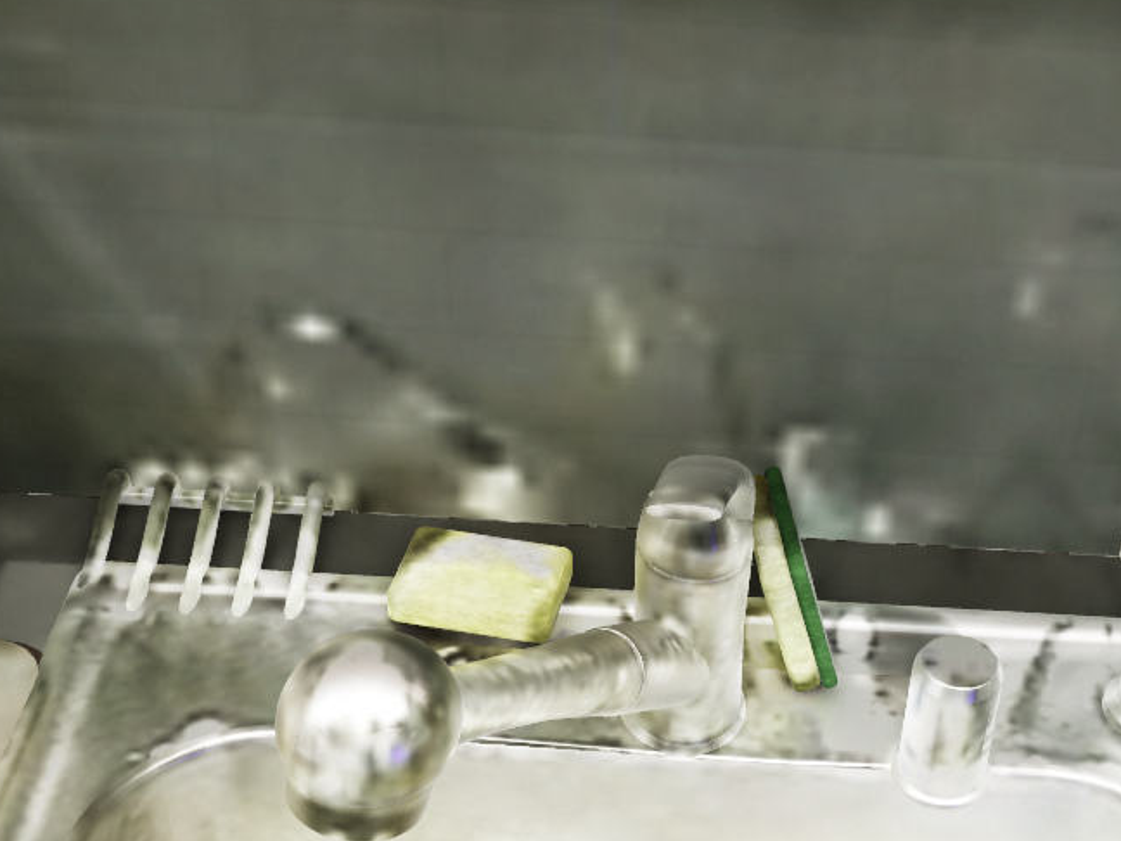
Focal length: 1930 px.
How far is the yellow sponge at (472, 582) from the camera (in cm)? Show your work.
Real size ≈ 7.8 cm
Endpoints: (396, 571), (563, 597)
Size in the image = √((563 − 396)² + (597 − 571)²) = 169 px
Depth = focal length × real size / size in the image = 1930 × 7.8 / 169 = 89.1 cm
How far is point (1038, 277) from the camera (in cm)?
86.3
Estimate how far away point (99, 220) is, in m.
0.850
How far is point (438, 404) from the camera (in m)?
0.908
